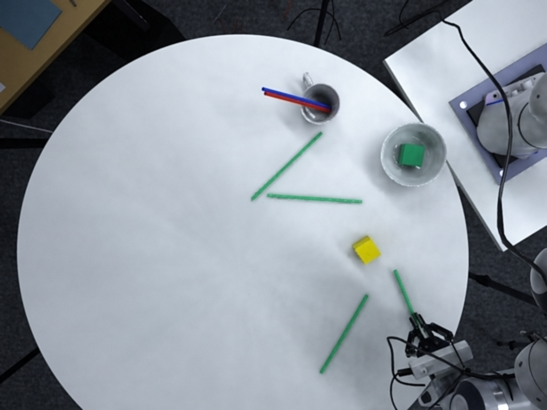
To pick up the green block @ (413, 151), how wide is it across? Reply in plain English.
About 6.1 centimeters.
